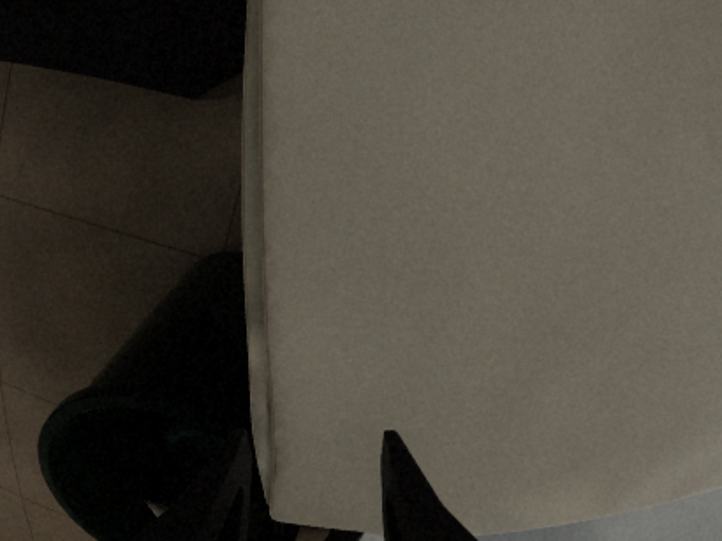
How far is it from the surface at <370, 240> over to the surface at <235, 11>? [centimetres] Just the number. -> 57.7
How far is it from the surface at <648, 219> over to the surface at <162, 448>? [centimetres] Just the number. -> 80.4
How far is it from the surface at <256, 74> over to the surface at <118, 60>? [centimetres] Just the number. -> 60.6
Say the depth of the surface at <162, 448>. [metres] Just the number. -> 0.718
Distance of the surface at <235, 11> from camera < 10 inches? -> No.
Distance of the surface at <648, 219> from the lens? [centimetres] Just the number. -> 14.6
